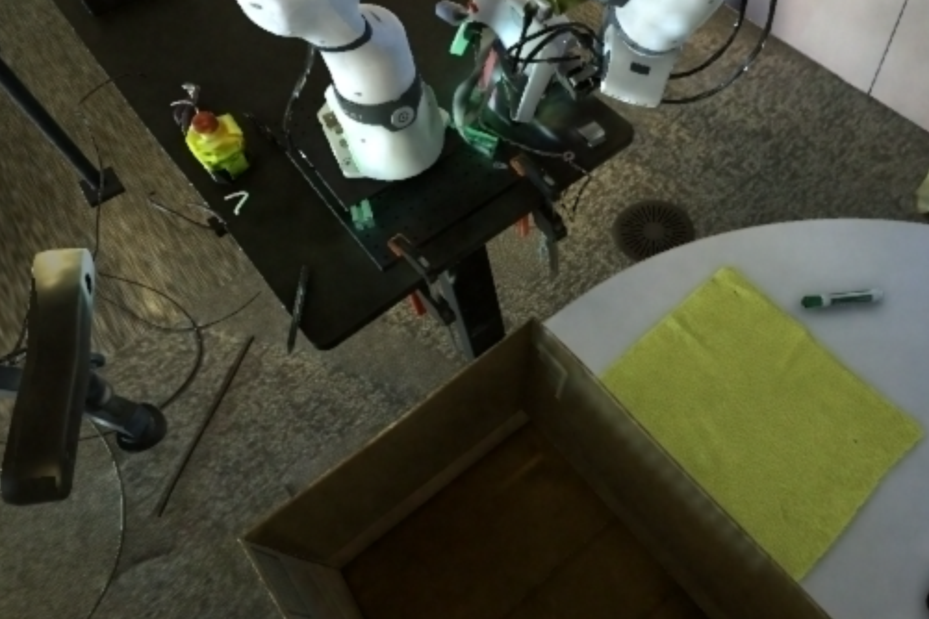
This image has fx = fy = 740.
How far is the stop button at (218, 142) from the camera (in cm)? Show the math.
True size ≈ 11.1 cm
Edges: (196, 115), (243, 173)
Apparent size = √((243 − 196)² + (173 − 115)²) = 75 px
Distance from the camera = focal length × true size ÷ apparent size = 740 × 11.1 ÷ 75 = 109.5 cm
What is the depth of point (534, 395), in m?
0.912
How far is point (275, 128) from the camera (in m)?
1.227
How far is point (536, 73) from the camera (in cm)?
103.7
